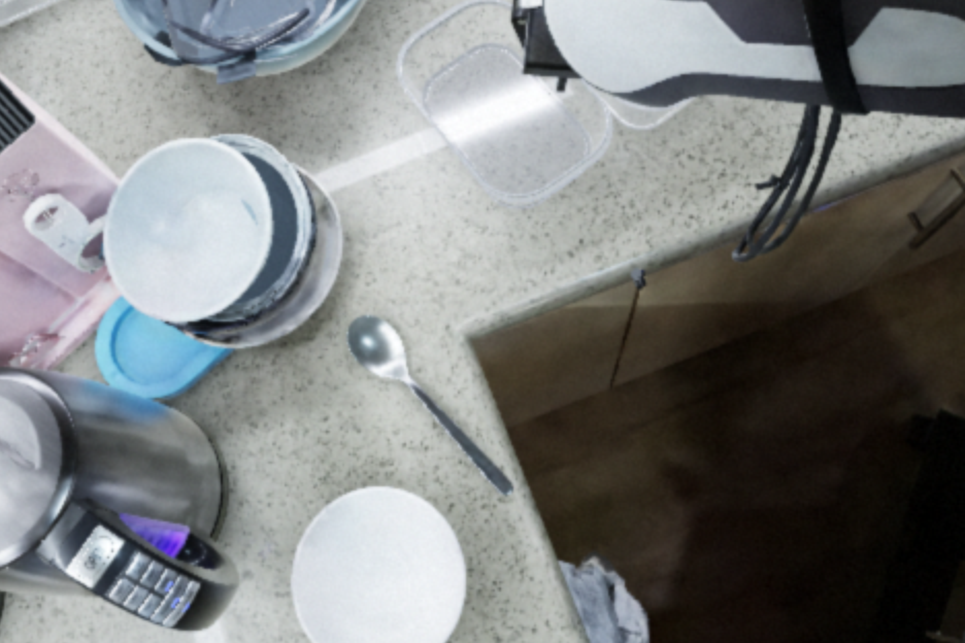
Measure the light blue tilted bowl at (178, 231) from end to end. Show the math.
Real span ≈ 14.8 cm
Opposite edges: (187, 138), (187, 320)
Apparent span = 320 - 138 = 182 px
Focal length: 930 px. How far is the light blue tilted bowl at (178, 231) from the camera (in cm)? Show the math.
Depth = focal length · real span / apparent span = 930 · 14.8 / 182 = 75.6 cm
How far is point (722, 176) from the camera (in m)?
0.811
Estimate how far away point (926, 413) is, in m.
1.508
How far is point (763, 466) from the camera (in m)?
1.513
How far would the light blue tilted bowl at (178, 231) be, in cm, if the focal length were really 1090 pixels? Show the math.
Depth = focal length · real span / apparent span = 1090 · 14.8 / 182 = 88.6 cm
